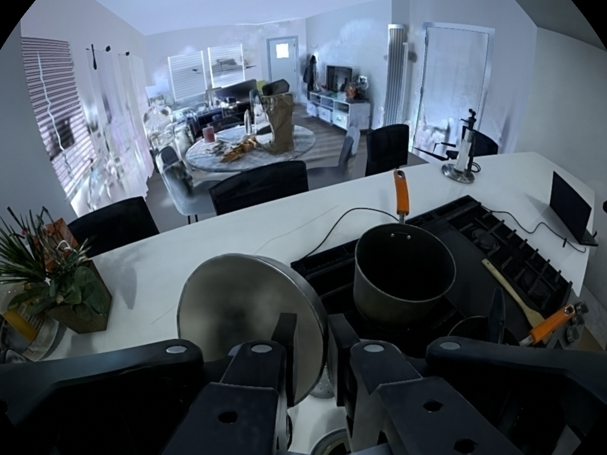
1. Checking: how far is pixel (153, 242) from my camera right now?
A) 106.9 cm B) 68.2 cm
B)
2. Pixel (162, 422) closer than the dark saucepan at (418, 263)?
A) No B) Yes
B)
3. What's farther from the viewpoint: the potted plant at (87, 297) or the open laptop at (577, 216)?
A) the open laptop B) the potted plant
A)
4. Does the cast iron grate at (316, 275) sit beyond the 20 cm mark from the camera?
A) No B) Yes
B)
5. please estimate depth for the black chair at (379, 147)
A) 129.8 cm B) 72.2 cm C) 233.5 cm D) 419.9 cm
A)
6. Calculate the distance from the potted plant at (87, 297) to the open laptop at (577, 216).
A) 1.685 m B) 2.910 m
A)
